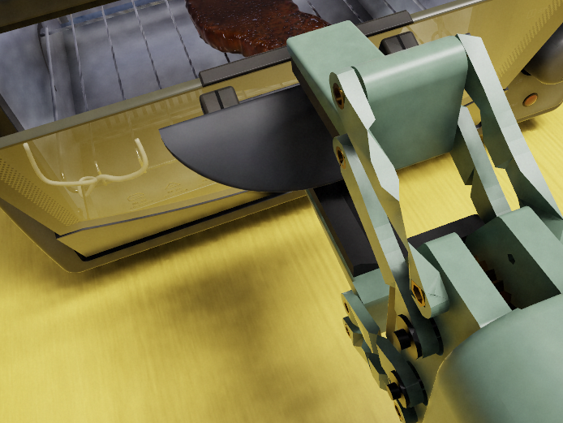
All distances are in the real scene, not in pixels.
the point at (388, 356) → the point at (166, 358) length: 18.2 centimeters
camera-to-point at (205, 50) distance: 42.0 centimeters
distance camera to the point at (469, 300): 9.8 centimeters
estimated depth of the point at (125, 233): 30.1 centimeters
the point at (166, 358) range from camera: 30.4 centimeters
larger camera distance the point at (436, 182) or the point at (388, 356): the point at (436, 182)
